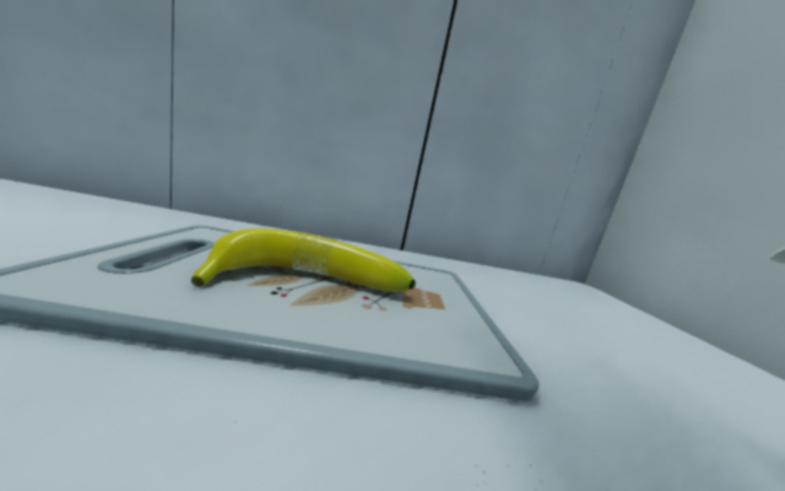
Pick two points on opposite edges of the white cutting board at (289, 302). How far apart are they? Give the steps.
True size: about 36.8 cm
Opposite edges: (29, 262), (503, 335)
Size in the image = sqrt((503 - 29)^2 + (335 - 262)^2) = 480 px
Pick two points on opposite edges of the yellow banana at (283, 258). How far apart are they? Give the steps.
True size: about 16.0 cm
Opposite edges: (207, 257), (394, 261)
Size in the image = sqrt((394 - 207)^2 + (261 - 257)^2) = 187 px
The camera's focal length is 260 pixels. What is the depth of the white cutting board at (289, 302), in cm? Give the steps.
Distance from the camera = focal length * true size / size in the image = 260 * 36.8 / 480 = 19.9 cm
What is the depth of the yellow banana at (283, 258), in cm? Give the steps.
Distance from the camera = focal length * true size / size in the image = 260 * 16.0 / 187 = 22.2 cm
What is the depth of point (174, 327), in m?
0.15
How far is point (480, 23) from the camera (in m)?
0.44
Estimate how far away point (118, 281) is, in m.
0.19
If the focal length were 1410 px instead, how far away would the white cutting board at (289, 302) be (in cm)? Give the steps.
Distance from the camera = focal length * true size / size in the image = 1410 * 36.8 / 480 = 108.1 cm
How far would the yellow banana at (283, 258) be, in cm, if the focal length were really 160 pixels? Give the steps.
Distance from the camera = focal length * true size / size in the image = 160 * 16.0 / 187 = 13.7 cm
